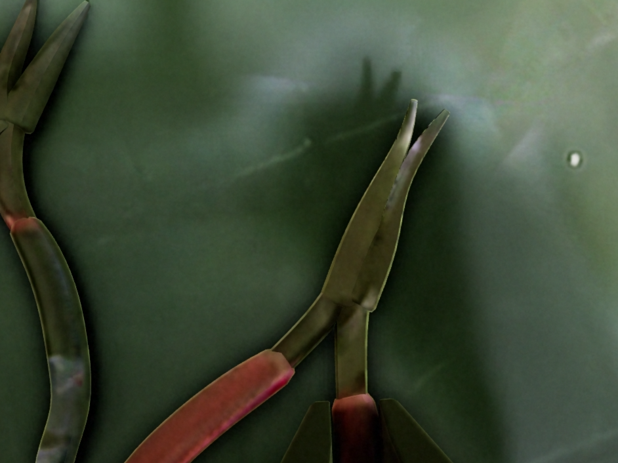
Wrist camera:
Please state the horizontal and vertical adjustment that aligns the gripper's axis with the dark pliers @ (21, 92).
Options: 0.072 meters to the right, 0.048 meters down | 0.072 meters to the left, 0.048 meters up | 0.072 meters to the left, 0.048 meters down | 0.072 meters to the right, 0.048 meters up
0.072 meters to the left, 0.048 meters up
How far is it, along the gripper's heading, from the fingertips to the dark pliers @ (21, 92)?
Options: 0.103 meters | 0.057 meters | 0.185 meters
0.057 meters
